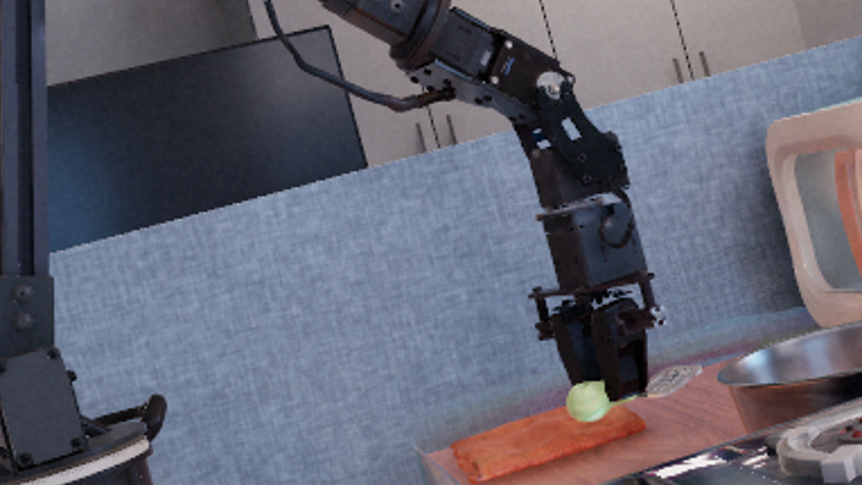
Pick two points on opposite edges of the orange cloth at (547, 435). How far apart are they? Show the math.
Real size: about 10.7 cm
Opposite edges: (458, 464), (629, 410)
Size in pixels = sqrt((629 - 458)^2 + (464 - 410)^2) = 179 px
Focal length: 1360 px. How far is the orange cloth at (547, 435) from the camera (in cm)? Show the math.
Distance = focal length * real size / size in pixels = 1360 * 10.7 / 179 = 81.3 cm
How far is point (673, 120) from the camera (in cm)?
100.0
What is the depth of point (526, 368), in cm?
100.1
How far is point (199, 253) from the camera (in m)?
0.996
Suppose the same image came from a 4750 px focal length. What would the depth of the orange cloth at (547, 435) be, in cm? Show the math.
Distance = focal length * real size / size in pixels = 4750 * 10.7 / 179 = 283.9 cm
